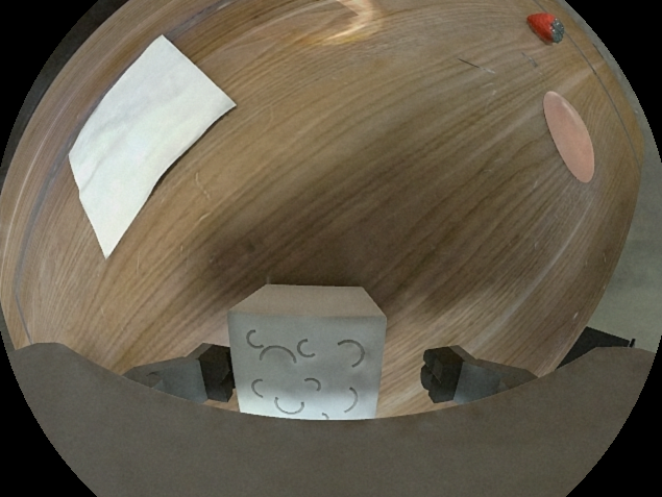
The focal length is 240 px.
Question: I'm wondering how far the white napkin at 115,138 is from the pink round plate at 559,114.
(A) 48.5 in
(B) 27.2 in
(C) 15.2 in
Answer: C

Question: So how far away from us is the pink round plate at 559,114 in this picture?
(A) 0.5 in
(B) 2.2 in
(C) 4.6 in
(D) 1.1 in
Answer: C

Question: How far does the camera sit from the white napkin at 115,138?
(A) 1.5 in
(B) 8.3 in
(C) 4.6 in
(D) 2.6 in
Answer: C

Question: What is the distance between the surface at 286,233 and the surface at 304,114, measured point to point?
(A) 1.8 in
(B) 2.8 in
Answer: B

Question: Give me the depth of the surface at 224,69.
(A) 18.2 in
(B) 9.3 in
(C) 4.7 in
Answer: C

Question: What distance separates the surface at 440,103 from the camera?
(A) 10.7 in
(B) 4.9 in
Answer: B

